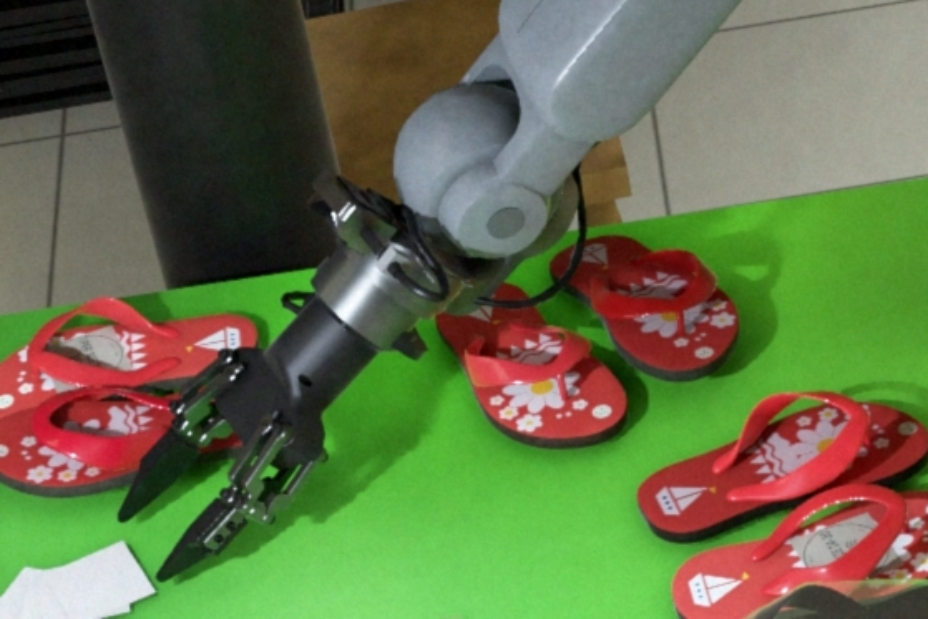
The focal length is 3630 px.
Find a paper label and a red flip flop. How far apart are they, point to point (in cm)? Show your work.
Paper label: pixel (98, 586), depth ≈ 208.0 cm
Red flip flop: pixel (782, 455), depth ≈ 209.9 cm
Offset across the image ≈ 39.8 cm
Depth offset = 209.9 - 208.0 = 1.9 cm
Straight-line distance = sqrt(offset across the image^2 + depth offset^2) = sqrt(39.8^2 + 1.9^2) = 39.8 cm
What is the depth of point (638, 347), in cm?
217.5
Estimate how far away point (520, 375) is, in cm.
214.7
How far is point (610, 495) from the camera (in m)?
2.107
